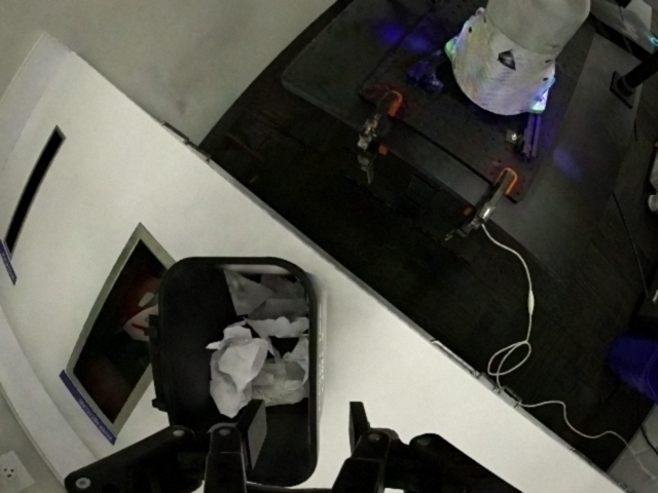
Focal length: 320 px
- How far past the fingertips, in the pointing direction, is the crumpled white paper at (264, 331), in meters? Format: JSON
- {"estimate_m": 0.159}
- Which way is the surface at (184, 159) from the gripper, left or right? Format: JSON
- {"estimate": "left"}
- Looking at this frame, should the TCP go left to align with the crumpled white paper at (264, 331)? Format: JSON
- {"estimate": true}
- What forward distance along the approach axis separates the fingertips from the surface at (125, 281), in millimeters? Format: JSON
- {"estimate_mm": 288}
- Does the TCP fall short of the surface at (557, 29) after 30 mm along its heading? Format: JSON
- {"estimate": true}
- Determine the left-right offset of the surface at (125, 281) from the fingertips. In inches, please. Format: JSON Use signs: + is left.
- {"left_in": 12.5}
